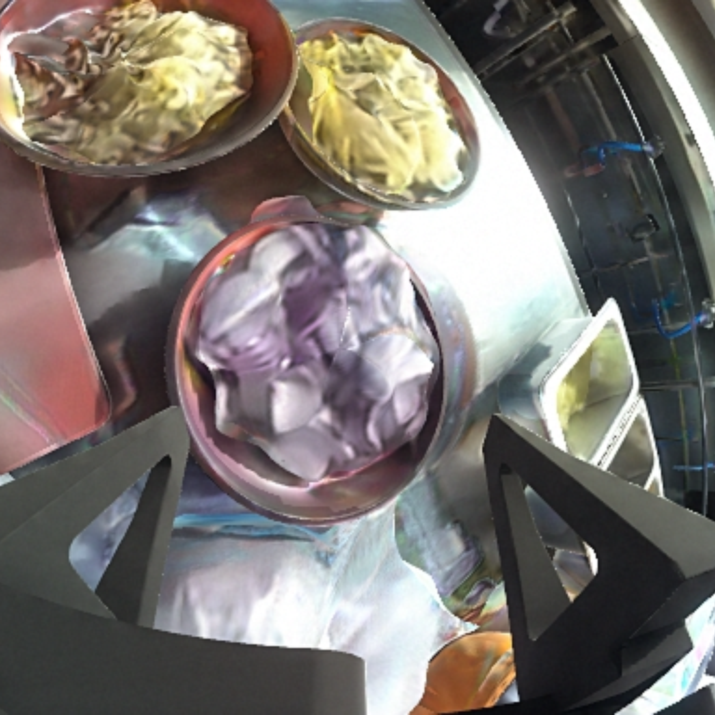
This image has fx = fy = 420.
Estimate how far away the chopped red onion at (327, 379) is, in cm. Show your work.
True span ≈ 14.0 cm
Opposite edges: (284, 229), (354, 470)
Span in the image = sqrt((354 - 284)^2 + (470 - 229)^2) = 251 px
Distance from the camera = focal length * true span / span in the image = 420 * 14.0 / 251 = 23.4 cm
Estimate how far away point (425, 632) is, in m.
0.23
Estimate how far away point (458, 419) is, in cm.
31.6
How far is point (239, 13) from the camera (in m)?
0.20
